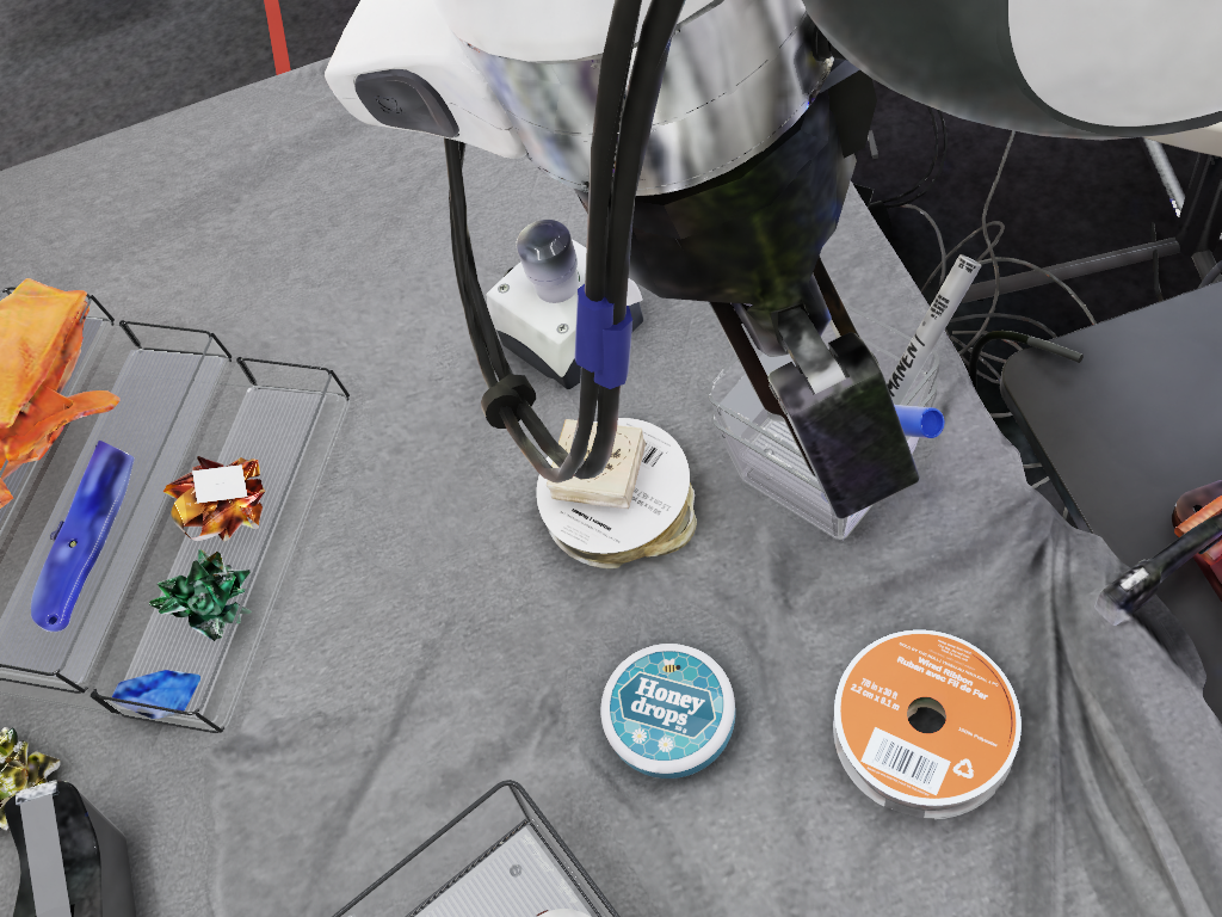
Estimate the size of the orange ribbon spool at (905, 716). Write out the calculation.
Real size ~ 9.8 cm
Edges: (836, 694), (1015, 753)
Size in the image = sqrt((1015 - 836)**2 + (753 - 694)**2) = 188 px
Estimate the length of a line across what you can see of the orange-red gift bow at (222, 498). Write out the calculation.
Real size ~ 5.5 cm
Edges: (175, 498), (261, 498)
Size in the image = 261 - 175 = 86 px
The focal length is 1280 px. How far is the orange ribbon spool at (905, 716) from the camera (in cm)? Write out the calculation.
Depth = focal length * real size / size in the image = 1280 * 9.8 / 188 = 66.7 cm
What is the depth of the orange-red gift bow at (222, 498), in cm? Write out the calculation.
Depth = focal length * real size / size in the image = 1280 * 5.5 / 86 = 81.9 cm
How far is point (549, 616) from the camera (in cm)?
79.6
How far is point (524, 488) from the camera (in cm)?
84.8
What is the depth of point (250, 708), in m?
0.800
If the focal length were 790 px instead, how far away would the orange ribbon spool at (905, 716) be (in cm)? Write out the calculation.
Depth = focal length * real size / size in the image = 790 * 9.8 / 188 = 41.2 cm
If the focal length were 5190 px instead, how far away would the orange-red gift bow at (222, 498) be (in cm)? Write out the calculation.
Depth = focal length * real size / size in the image = 5190 * 5.5 / 86 = 331.9 cm
